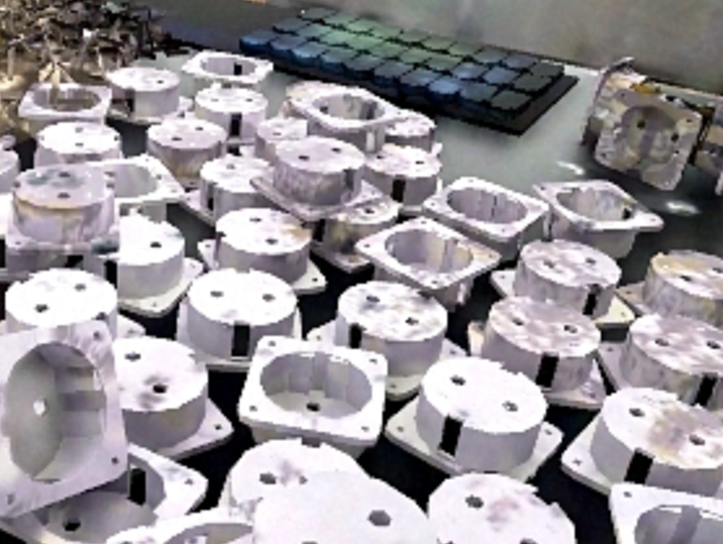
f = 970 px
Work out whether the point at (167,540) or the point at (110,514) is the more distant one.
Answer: the point at (110,514)
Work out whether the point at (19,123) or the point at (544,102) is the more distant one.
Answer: the point at (544,102)
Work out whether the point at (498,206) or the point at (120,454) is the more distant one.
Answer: the point at (498,206)
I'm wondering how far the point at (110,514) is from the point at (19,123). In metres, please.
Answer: 0.294 m
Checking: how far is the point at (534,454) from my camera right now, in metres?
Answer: 0.327 m
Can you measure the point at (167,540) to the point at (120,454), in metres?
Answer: 0.047 m
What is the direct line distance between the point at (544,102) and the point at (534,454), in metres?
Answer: 0.352 m
